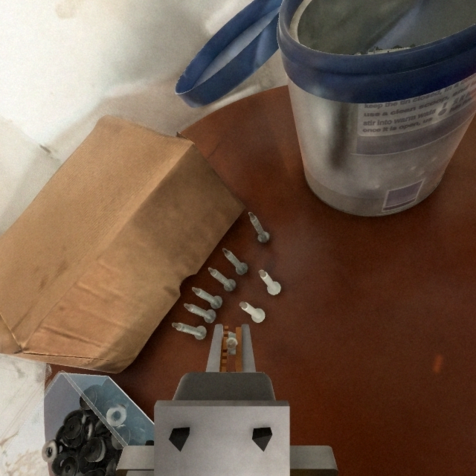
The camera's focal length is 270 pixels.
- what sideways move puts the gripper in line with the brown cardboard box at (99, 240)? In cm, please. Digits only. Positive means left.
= +10.7
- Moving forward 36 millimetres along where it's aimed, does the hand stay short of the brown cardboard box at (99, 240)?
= yes
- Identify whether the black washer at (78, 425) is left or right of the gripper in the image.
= left
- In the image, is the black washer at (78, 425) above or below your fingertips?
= below
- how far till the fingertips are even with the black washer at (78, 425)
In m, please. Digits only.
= 0.036
